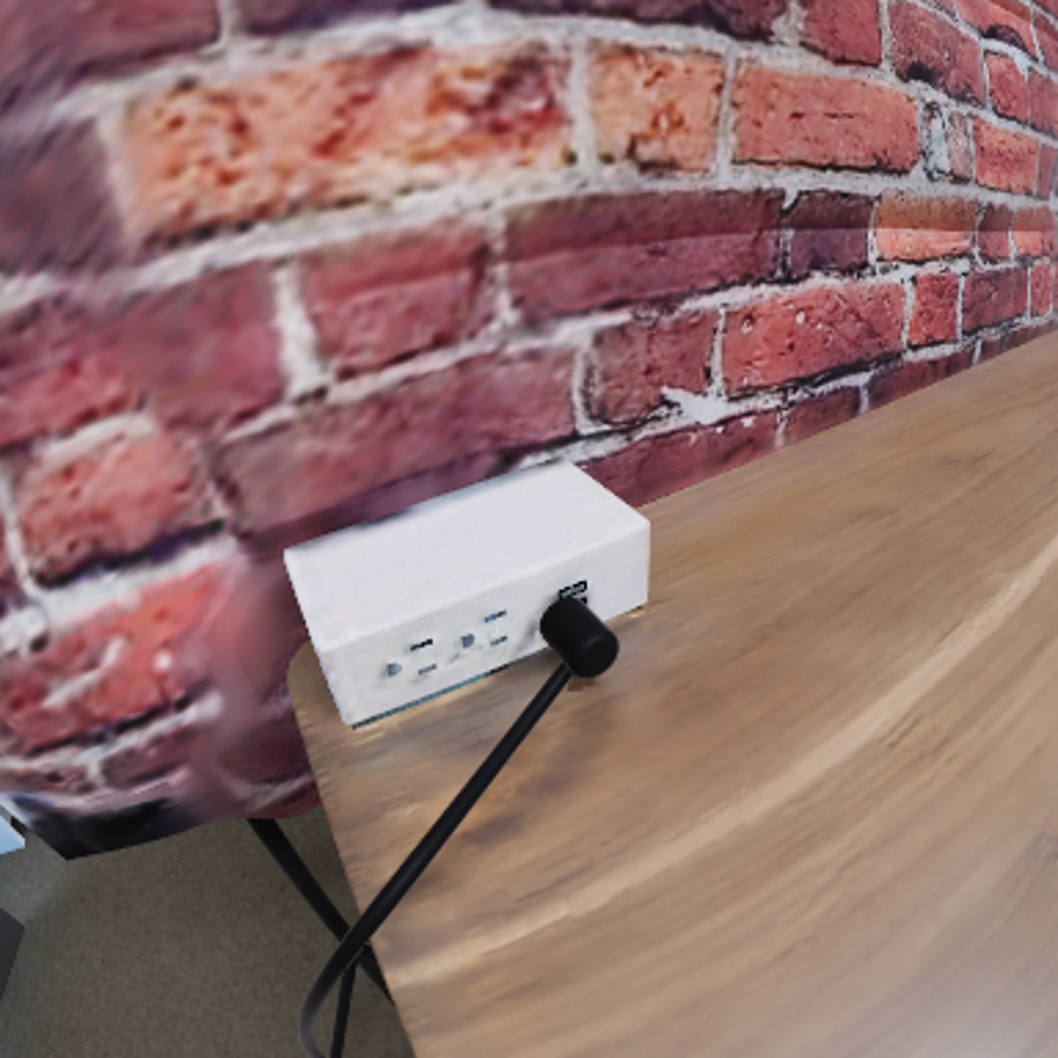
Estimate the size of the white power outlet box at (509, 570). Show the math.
Real size ≈ 13.7 cm
Edges: (312, 641), (650, 521)
Size in the image = √((650 - 312)² + (641 - 521)²) = 359 px
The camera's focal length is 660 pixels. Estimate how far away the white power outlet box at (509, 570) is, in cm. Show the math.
Distance from the camera = focal length × real size / size in the image = 660 × 13.7 / 359 = 25.2 cm
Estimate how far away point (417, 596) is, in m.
0.24
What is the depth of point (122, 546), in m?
0.27
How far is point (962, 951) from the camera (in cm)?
12.2
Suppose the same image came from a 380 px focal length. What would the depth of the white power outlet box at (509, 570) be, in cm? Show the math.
Distance from the camera = focal length × real size / size in the image = 380 × 13.7 / 359 = 14.5 cm
